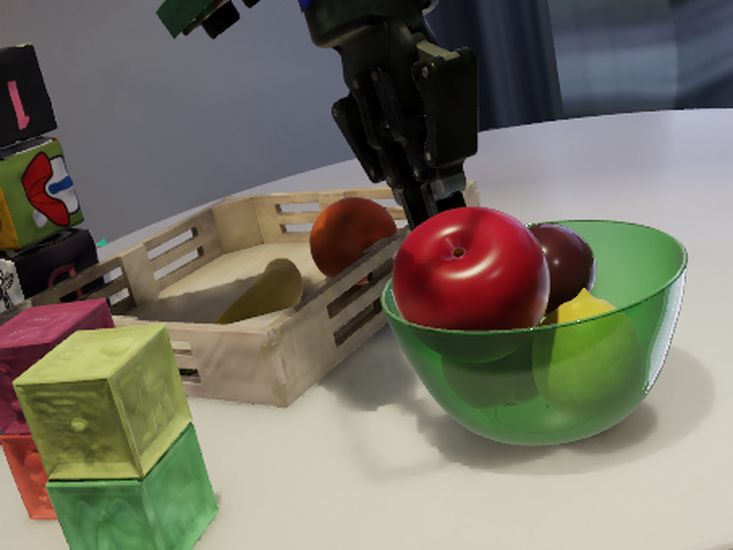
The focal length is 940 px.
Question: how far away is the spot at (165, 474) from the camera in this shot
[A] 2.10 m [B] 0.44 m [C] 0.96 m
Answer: [B] 0.44 m

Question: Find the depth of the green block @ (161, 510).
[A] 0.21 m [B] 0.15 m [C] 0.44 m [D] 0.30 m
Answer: [C] 0.44 m

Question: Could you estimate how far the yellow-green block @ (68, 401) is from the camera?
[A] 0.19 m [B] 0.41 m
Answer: [B] 0.41 m

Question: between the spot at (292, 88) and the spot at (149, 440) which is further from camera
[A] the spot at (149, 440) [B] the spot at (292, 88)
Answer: [B] the spot at (292, 88)

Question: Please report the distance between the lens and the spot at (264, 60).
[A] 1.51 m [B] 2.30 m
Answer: [A] 1.51 m

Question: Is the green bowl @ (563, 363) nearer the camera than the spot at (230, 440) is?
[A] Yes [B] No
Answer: [A] Yes

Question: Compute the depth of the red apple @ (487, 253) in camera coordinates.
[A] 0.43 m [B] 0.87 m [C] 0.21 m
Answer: [A] 0.43 m

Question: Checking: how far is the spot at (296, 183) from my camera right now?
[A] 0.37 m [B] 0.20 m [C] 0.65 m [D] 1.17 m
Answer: [D] 1.17 m

